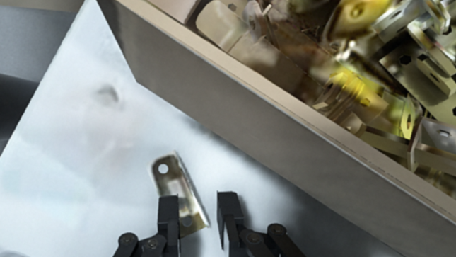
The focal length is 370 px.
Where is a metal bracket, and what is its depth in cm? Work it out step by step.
Position in the image: (188, 203)
Endpoints: (159, 156), (193, 232)
Size in the image = √((193 - 159)² + (232 - 156)²) = 83 px
Actual size ≈ 4.0 cm
Distance from the camera = focal length × actual size / size in the image = 370 × 4.0 / 83 = 17.8 cm
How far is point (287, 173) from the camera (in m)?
0.116
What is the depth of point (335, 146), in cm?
6.7
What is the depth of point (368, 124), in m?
0.168
